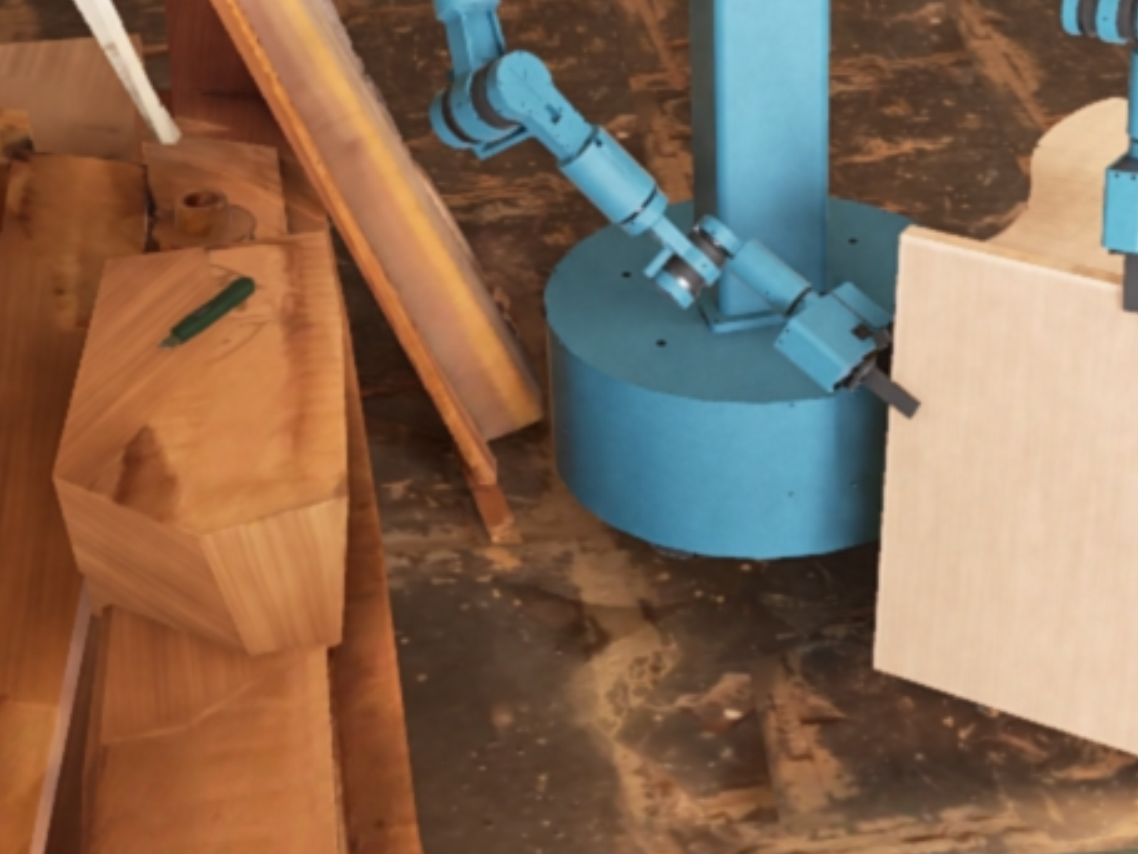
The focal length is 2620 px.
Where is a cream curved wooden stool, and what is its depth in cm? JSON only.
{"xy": [1101, 418], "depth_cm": 281.8}
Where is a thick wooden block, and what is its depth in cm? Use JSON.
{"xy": [185, 500], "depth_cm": 242.7}
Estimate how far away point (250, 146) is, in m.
3.408
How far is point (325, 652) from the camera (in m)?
2.486
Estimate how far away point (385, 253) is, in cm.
346.3
